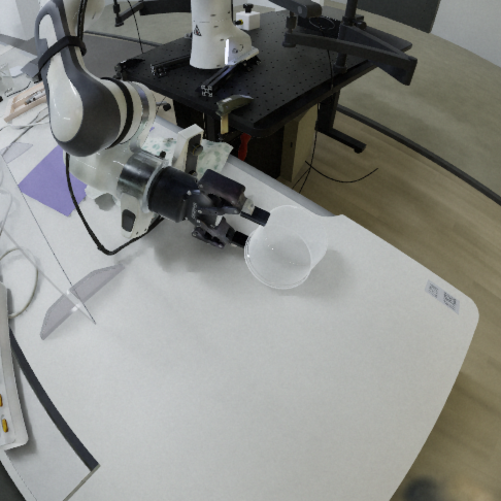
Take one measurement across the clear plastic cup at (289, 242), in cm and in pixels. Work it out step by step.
True span ≈ 12.5 cm
Endpoints: (258, 279), (314, 215)
Apparent span = sqrt((314 - 258)^2 + (279 - 215)^2) = 85 px
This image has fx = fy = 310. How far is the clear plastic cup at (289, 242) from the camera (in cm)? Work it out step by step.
Distance = focal length * true span / apparent span = 310 * 12.5 / 85 = 45.6 cm
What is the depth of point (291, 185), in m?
1.618
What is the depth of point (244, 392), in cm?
38.9
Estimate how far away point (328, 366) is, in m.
0.418
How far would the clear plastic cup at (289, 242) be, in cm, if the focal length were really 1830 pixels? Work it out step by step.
Distance = focal length * true span / apparent span = 1830 * 12.5 / 85 = 269.1 cm
